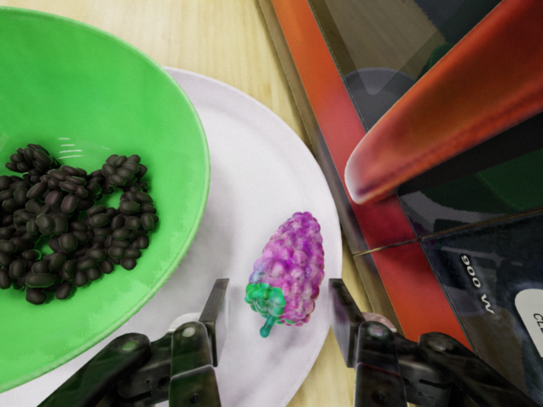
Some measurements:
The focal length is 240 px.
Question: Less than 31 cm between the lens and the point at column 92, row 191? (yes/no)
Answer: yes

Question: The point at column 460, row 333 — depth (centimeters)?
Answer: ~11.0 cm

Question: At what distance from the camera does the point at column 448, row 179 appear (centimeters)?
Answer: ~10.3 cm

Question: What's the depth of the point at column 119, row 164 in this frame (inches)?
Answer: ~5.7 in

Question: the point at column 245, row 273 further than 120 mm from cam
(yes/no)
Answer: yes

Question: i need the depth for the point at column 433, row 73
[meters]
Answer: ~0.065 m

